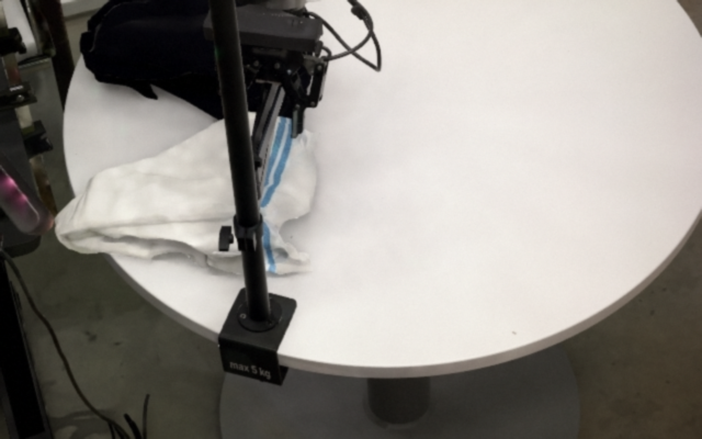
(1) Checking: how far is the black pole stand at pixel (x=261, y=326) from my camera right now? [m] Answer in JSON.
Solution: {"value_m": 2.52}
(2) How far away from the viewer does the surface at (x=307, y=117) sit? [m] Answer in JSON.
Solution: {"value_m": 2.76}
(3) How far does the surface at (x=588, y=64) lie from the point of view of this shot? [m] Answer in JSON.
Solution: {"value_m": 2.81}
